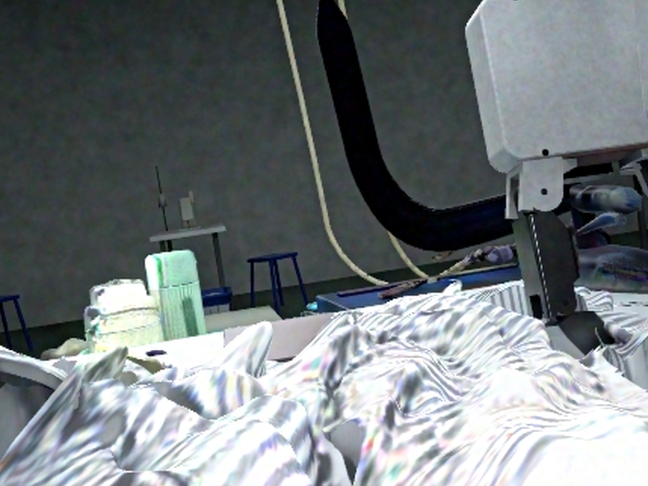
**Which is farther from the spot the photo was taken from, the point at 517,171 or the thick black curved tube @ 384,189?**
the thick black curved tube @ 384,189

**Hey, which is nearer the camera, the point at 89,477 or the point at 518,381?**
the point at 89,477

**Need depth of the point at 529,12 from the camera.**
~60 centimetres

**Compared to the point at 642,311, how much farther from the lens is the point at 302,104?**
~68 centimetres

